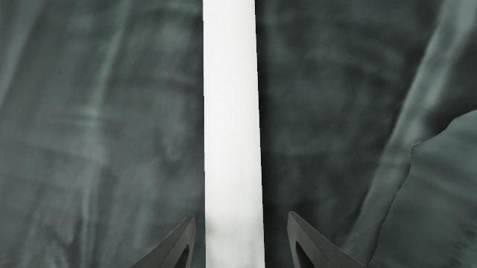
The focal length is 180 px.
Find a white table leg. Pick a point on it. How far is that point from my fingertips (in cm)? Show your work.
Where the fingertips would meet: at (241, 221), depth ≈ 10.6 cm
White table leg: at (241, 199), depth ≈ 9.1 cm
Ahead = object depth - fingertip depth = 9.1 - 10.6 = -1.5 cm
Right of the fingertips ≈ 0.0 cm
Down from the fingertips ≈ -1.9 cm
Straight-line distance = √(ahead² + right² + down²) = √((-1.5)² + 0.0² + (-1.9)²) = 2.4 cm
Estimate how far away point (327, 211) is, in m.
0.129
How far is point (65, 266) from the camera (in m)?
0.127
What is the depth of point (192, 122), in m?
0.122
